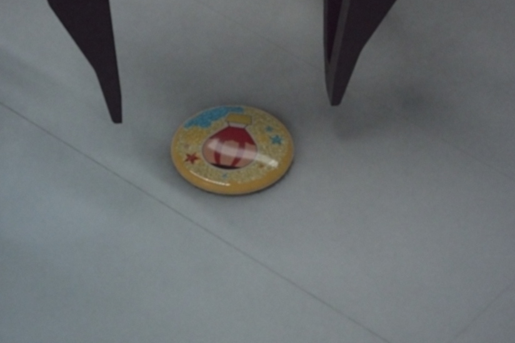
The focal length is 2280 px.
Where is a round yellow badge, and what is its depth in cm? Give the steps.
Position in the image: (253, 144)
Edges: (171, 149), (293, 149)
Apparent span = 293 - 171 = 122 px
Actual span ≈ 4.4 cm
Depth = focal length · actual span / apparent span = 2280 · 4.4 / 122 = 82.2 cm
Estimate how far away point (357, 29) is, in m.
0.772
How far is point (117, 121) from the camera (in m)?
0.799
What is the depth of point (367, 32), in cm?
77.4
